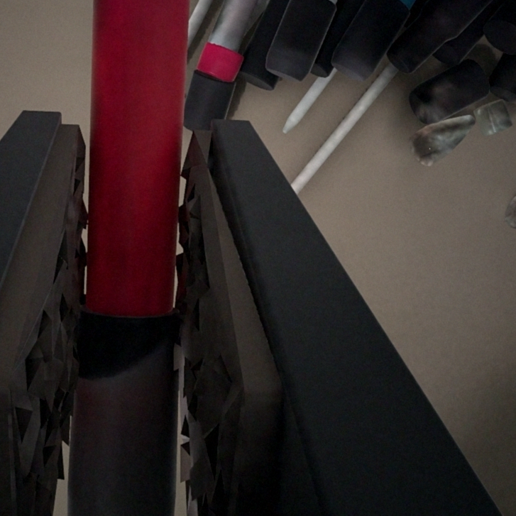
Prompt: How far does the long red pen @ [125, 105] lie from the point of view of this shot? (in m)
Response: 0.073 metres

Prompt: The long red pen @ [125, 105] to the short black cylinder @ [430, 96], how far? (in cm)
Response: 13.1 centimetres

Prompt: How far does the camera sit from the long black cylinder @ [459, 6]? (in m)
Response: 0.170 metres

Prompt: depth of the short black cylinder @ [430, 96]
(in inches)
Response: 7.1 inches

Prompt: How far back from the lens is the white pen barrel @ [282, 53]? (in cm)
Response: 17.0 centimetres

